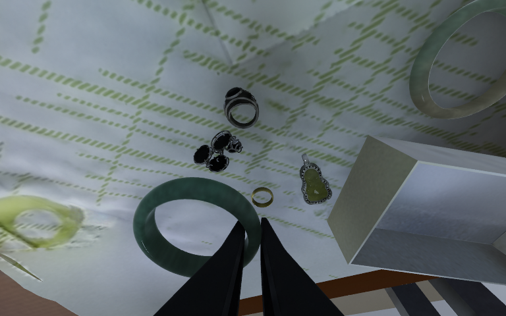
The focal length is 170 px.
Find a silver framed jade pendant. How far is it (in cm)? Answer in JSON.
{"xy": [313, 186], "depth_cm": 15.5}
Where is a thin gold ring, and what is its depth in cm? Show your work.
Pixel: (261, 205)
Edge pixels: (251, 197), (273, 197)
Apparent span = 273 − 251 = 22 px
True span ≈ 2.2 cm
Distance = focal length × true span ÷ apparent span = 170 × 2.2 ÷ 22 = 17.0 cm
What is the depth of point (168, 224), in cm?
18.6
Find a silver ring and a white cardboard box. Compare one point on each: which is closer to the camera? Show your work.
Silver ring: pixel (232, 101), depth ≈ 11.3 cm
White cardboard box: pixel (394, 205), depth ≈ 16.7 cm
Depths: 11.3 < 16.7
Closer: silver ring
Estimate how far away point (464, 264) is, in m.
0.15
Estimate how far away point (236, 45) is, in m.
0.12
